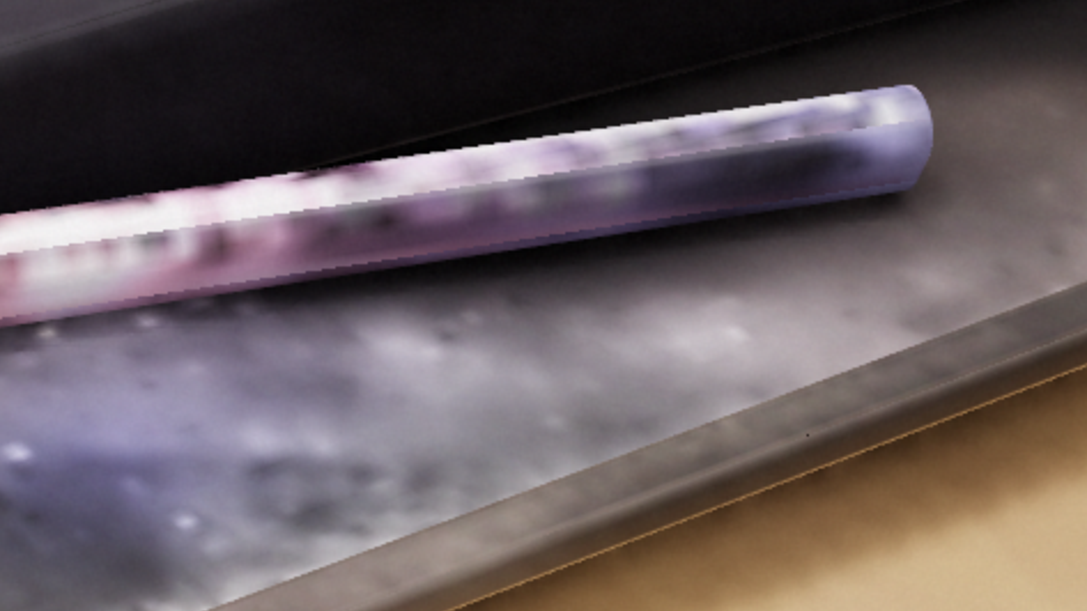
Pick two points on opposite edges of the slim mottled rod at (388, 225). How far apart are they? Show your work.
Actual size ≈ 1.2 cm
Edge pixels: (379, 160), (395, 268)
Size in pixels = √((395 - 379)² + (268 - 160)²) = 109 px
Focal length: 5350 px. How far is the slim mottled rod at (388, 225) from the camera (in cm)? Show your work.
Depth = focal length · actual size / size in pixels = 5350 · 1.2 / 109 = 58.9 cm
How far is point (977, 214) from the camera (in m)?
0.577
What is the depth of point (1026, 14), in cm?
60.9
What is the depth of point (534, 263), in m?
0.561
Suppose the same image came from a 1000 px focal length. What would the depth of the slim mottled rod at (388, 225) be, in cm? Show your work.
Depth = focal length · actual size / size in pixels = 1000 · 1.2 / 109 = 11.0 cm
